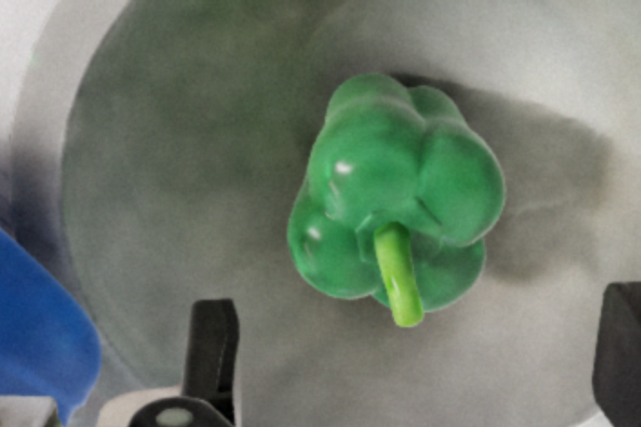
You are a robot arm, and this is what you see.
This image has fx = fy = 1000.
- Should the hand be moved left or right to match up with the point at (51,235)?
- The answer is left.
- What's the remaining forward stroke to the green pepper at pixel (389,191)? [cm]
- It's 4.7 centimeters.
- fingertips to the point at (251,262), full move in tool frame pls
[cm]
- Go 2.5 centimeters to the left, 2.7 centimeters down and 10.0 centimeters forward.
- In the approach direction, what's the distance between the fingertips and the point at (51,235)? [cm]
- Estimated 5.7 centimeters.
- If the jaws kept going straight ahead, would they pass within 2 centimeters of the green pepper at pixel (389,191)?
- Yes.
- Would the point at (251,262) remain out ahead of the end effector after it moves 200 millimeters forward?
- No.
